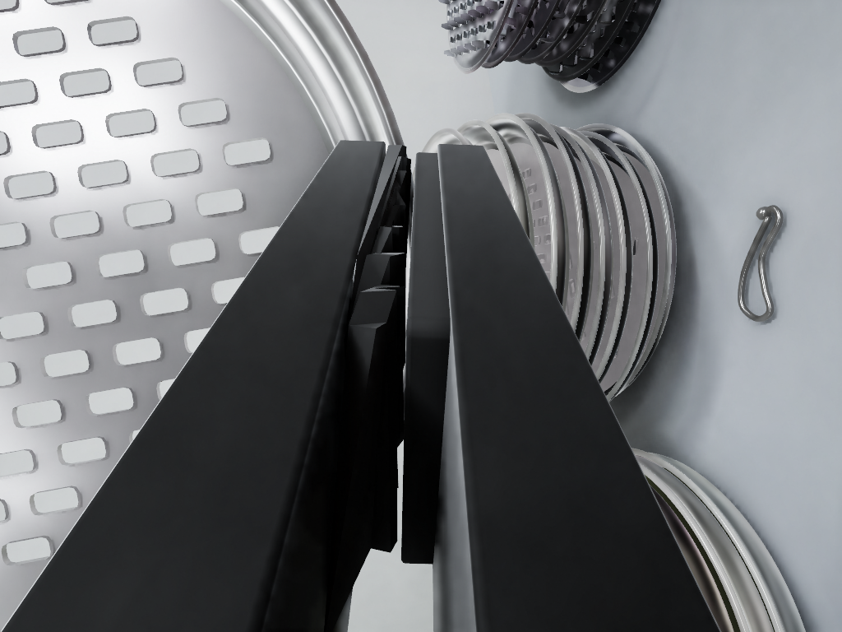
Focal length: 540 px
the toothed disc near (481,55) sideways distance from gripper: Right 32 millimetres
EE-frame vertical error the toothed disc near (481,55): Up 3 millimetres
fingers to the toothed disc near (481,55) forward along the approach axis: 234 millimetres
